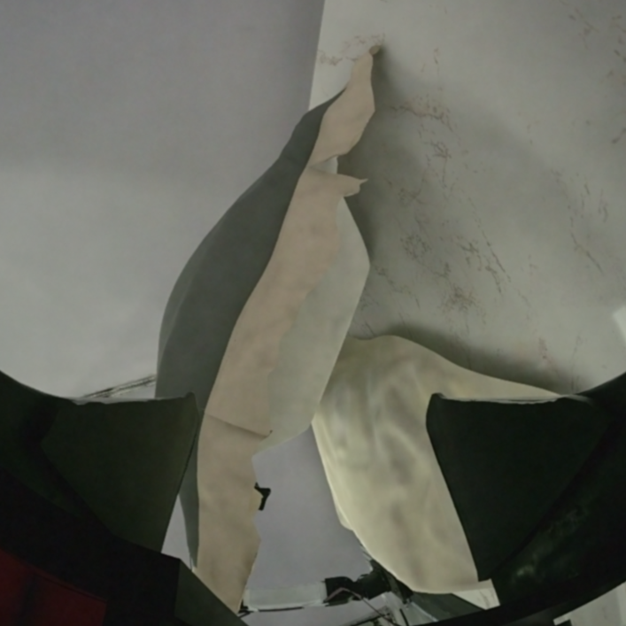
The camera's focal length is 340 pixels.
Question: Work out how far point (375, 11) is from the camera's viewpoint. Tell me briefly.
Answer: The range from the camera to point (375, 11) is 219 mm.

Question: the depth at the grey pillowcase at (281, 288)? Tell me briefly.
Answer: The range from the camera to the grey pillowcase at (281, 288) is 203 mm.

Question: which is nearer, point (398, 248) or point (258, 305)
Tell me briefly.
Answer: Between point (398, 248) and point (258, 305), the one more in the foreground is point (258, 305).

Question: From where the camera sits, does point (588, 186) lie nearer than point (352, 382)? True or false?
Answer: true

